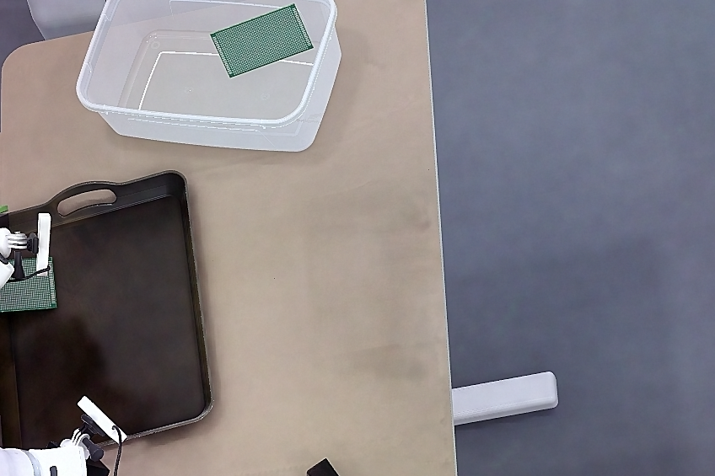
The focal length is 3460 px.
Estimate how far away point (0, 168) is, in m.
4.681
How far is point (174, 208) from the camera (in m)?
4.569
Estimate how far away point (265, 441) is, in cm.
434.8
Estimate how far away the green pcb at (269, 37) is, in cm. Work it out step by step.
Actual size ≈ 12.0 cm
Opposite edges: (220, 55), (304, 25)
Size in the image = √((304 − 220)² + (55 − 25)²) = 89 px
Depth = focal length × actual size / size in the image = 3460 × 12.0 / 89 = 466.5 cm
